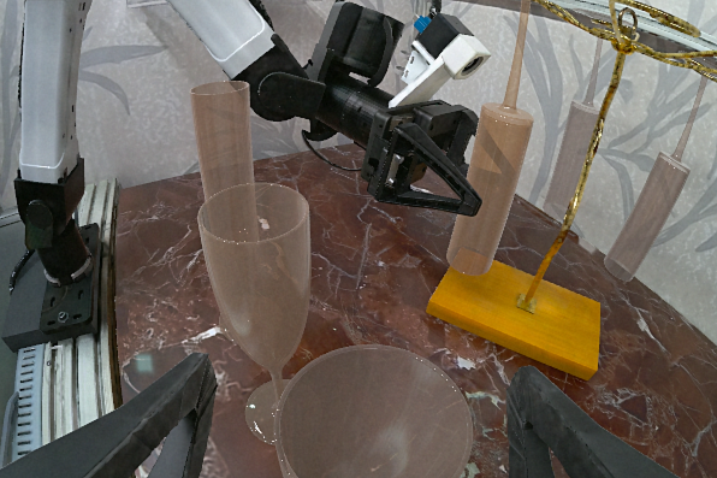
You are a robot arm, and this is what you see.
Prompt: Up-down offset from the TCP line to the clear wine glass at (501, 137), per the wrist camera (cm)? Reply in plain English.
Response: In the gripper frame, the vertical correction needed to align with the clear wine glass at (501, 137) is 3.3 cm up.

Prompt: what sideways move puts the gripper in line with the wine glass rack at (563, 329) (cm)? Reply in plain English.
Response: The off-center distance of the wine glass rack at (563, 329) from the gripper centerline is 23.4 cm to the right.

Prompt: Compute the lateral displacement of the clear wine glass at (501, 137) from the center of the fingertips. (Unit: cm) Reply in plain English.
Response: The arm's lateral step to align the jaws with the clear wine glass at (501, 137) is 9.4 cm to the right.

Prompt: lateral offset of the spot at pixel (427, 35) from the gripper fingers (cm)? Reply in plain English.
Response: To be in line with the spot at pixel (427, 35), the fingertips should slide 4.5 cm to the right.

Prompt: Please report the distance between the lens and the wine glass rack at (563, 329). (Unit: cm) Reply in plain English.
Response: From the viewpoint of this photo, the wine glass rack at (563, 329) is 33.1 cm away.

Prompt: depth of the clear wine glass at (501, 137)
(Unit: cm) Reply in plain English.
Response: In camera coordinates, the clear wine glass at (501, 137) has a depth of 22.6 cm.

Prompt: Where do I need to move, side to side and up and down, to be pointing at the spot at pixel (248, 389) (cm)? Reply in plain English.
Response: Before approaching the spot at pixel (248, 389), the arm must first move 10.0 cm to the left and 19.0 cm down.

Prompt: Estimate the camera's range to the spot at pixel (248, 389). (Unit: cm) Reply in plain English.
Response: The spot at pixel (248, 389) lies at roughly 29.3 cm from the camera.

